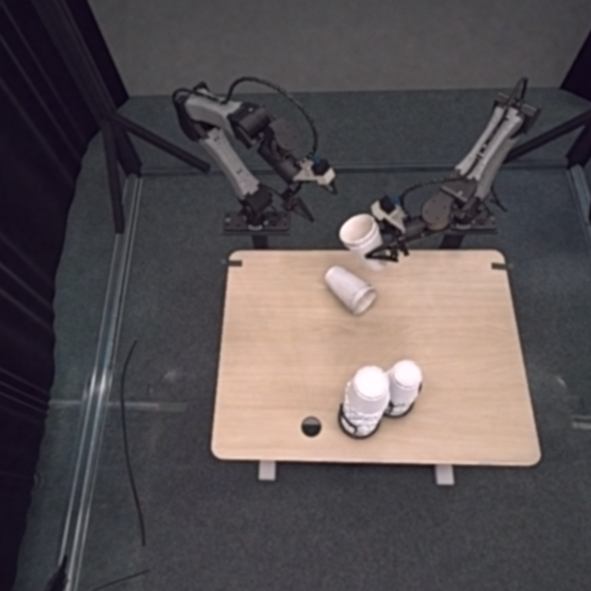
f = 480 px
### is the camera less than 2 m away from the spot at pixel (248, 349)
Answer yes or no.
yes

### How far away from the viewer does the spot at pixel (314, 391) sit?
1.25 m

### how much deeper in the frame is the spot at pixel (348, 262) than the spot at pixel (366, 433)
0.24 m

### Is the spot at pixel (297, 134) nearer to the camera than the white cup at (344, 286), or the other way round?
the spot at pixel (297, 134)

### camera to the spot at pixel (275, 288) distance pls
1.39 m

